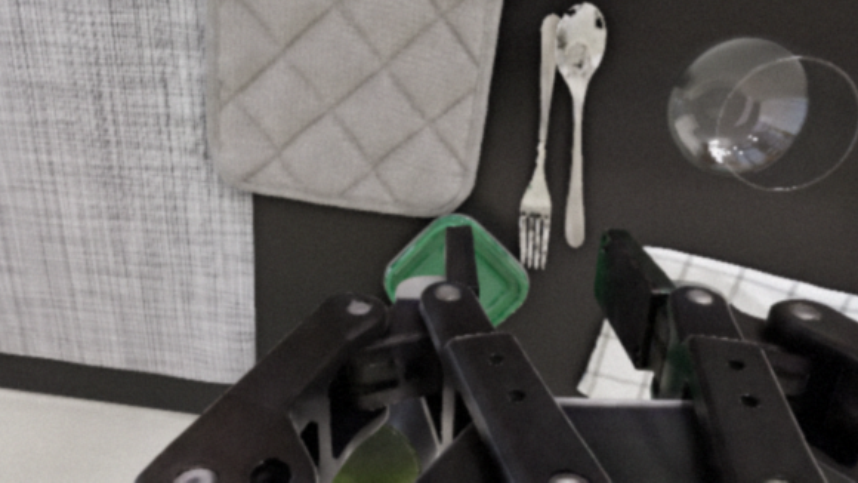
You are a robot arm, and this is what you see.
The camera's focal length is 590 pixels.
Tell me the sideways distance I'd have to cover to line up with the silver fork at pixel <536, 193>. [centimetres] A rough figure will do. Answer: 5 to the right
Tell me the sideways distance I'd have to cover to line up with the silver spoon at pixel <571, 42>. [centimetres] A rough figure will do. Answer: 7 to the right
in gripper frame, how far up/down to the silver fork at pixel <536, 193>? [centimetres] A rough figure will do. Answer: 7 down
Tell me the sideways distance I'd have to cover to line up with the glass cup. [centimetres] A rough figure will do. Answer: 20 to the right
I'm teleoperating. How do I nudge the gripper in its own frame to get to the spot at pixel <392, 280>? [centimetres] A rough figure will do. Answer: 6 to the left, 13 down and 24 forward
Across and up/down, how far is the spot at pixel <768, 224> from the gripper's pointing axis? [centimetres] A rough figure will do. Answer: 22 to the right and 9 down
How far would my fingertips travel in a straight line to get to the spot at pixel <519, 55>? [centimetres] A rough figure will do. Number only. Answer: 28
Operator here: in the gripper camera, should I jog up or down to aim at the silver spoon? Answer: up
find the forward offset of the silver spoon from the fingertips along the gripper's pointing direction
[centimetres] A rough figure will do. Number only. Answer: 27
